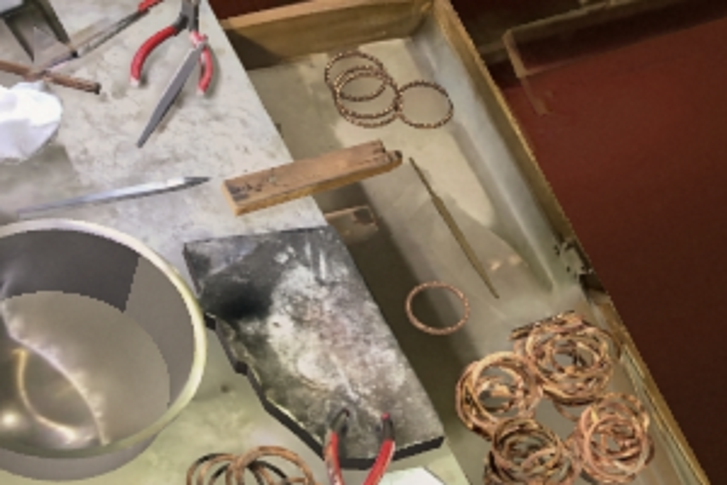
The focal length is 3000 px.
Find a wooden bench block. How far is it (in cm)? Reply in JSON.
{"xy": [258, 195], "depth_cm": 256.4}
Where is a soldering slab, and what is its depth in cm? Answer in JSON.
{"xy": [316, 314], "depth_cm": 249.1}
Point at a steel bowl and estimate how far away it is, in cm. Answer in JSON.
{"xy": [61, 350], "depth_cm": 248.5}
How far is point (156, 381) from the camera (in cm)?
245.6
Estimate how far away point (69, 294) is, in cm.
249.3
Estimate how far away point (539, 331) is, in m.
2.558
